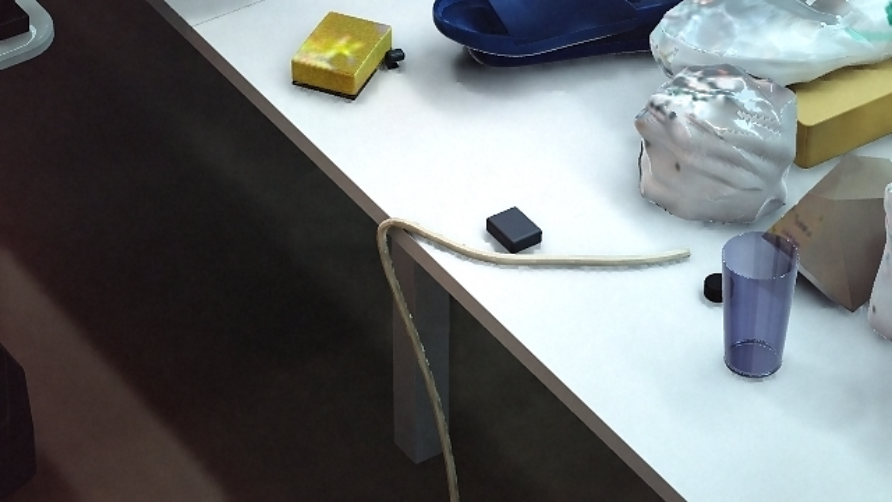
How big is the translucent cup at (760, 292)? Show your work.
Real size ≈ 14.0 cm
Edge pixels: (760, 231), (760, 377)
Size in the image = 377 - 231 = 146 px
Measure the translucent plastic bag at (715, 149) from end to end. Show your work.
Real size ≈ 15.7 cm
Edge pixels: (715, 64), (715, 222)
Size in the image = 222 - 64 = 158 px
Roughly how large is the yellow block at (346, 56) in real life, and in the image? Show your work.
Real size ≈ 8.8 cm
Edge pixels: (302, 45), (381, 65)
Size in the image = √((381 - 302)² + (65 - 45)²) = 81 px
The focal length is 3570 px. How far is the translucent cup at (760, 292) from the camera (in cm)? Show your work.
Distance = focal length × real size / size in the image = 3570 × 14.0 / 146 = 342.3 cm
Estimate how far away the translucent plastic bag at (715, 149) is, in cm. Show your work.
Distance = focal length × real size / size in the image = 3570 × 15.7 / 158 = 354.7 cm
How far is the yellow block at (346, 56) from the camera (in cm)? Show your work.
Distance = focal length × real size / size in the image = 3570 × 8.8 / 81 = 387.9 cm
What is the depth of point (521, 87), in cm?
371.7
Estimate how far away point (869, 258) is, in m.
3.44
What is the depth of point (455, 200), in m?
3.57
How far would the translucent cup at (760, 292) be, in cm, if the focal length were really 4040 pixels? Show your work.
Distance = focal length × real size / size in the image = 4040 × 14.0 / 146 = 387.4 cm
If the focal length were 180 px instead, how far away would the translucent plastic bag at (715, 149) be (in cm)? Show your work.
Distance = focal length × real size / size in the image = 180 × 15.7 / 158 = 17.9 cm
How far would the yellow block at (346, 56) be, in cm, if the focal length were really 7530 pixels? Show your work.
Distance = focal length × real size / size in the image = 7530 × 8.8 / 81 = 818.1 cm
